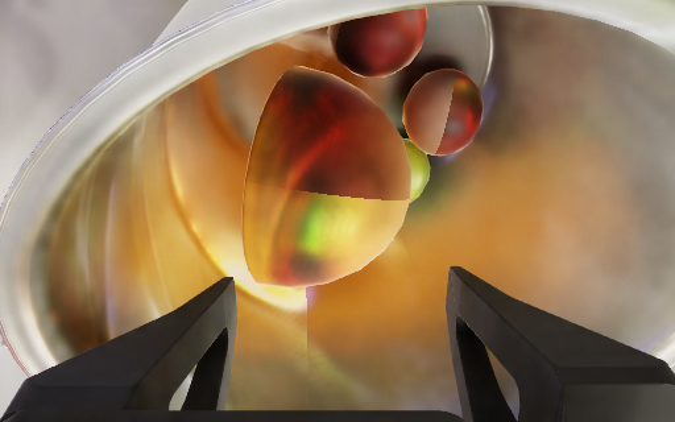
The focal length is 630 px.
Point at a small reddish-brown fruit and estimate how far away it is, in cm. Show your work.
Position in the image: (431, 108)
Edges: (412, 143), (474, 81)
Size in pixels = sqrt((474 - 412)^2 + (143 - 81)^2) = 88 px
True size: about 2.9 cm
Depth = focal length * true size / size in pixels = 630 * 2.9 / 88 = 20.8 cm
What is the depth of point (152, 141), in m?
0.190
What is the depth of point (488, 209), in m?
0.234
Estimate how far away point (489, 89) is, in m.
0.229
